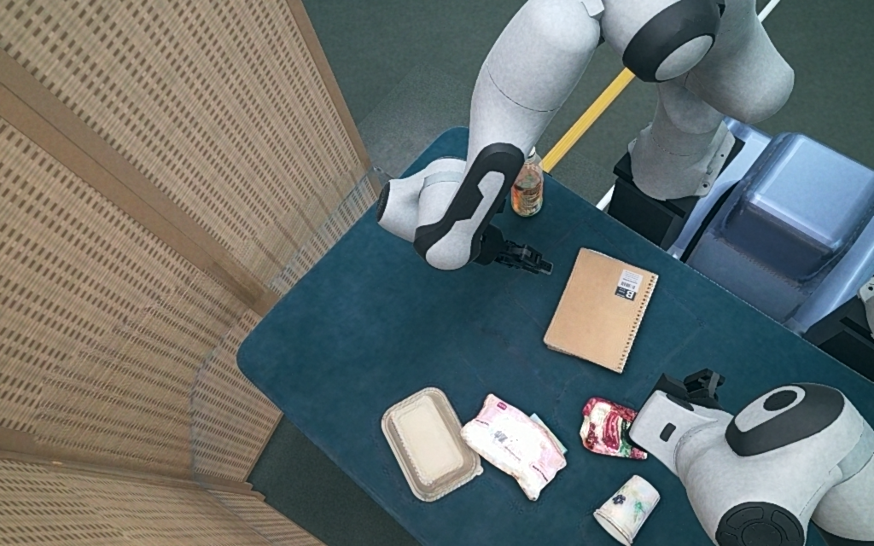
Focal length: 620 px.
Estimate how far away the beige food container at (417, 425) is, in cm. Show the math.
True size ≈ 18.6 cm
Edges: (404, 399), (454, 489)
Size in pixels = √((454 - 404)² + (489 - 399)²) = 103 px
Distance = focal length · true size / size in pixels = 620 · 18.6 / 103 = 112.0 cm
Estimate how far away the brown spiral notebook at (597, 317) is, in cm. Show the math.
True size ≈ 21.2 cm
Edges: (582, 359), (619, 260)
Size in pixels = √((619 - 582)² + (359 - 260)²) = 106 px
Distance = focal length · true size / size in pixels = 620 · 21.2 / 106 = 124.0 cm
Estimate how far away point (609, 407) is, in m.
1.11
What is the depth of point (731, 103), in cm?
91.5
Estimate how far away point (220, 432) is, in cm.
161.0
